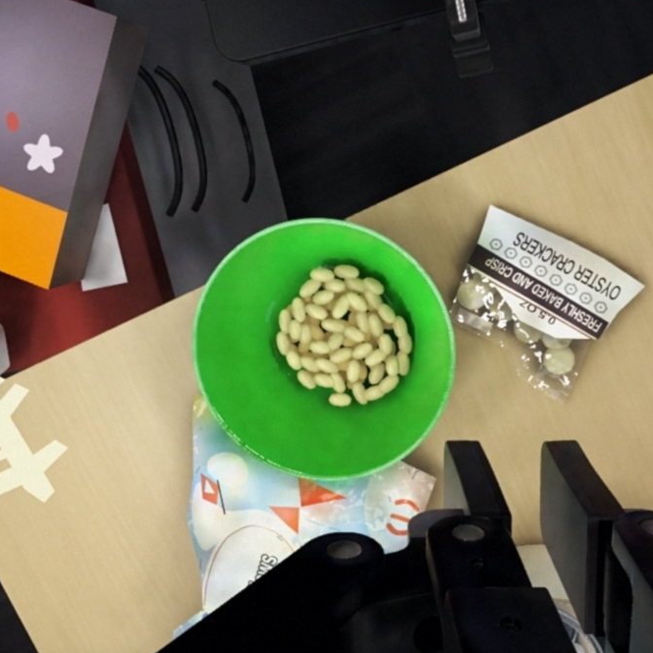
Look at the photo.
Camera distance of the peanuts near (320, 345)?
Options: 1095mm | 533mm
533mm
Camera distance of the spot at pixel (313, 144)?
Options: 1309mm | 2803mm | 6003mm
1309mm
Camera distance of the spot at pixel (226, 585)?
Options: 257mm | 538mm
538mm
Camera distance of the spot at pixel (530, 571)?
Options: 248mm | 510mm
510mm
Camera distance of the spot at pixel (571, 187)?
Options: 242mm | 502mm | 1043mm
502mm
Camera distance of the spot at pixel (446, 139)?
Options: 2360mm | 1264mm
1264mm
